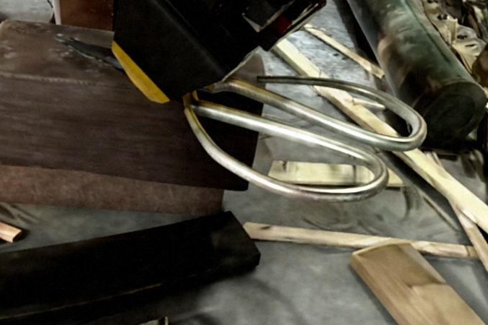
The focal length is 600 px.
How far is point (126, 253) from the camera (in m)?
0.355
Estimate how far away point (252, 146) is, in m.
0.357
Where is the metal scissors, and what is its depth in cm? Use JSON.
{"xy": [355, 133], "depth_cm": 27.8}
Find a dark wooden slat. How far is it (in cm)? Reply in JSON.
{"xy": [100, 272], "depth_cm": 34.2}
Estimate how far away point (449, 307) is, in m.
0.366
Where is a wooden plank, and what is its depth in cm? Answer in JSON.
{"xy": [411, 287], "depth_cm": 37.3}
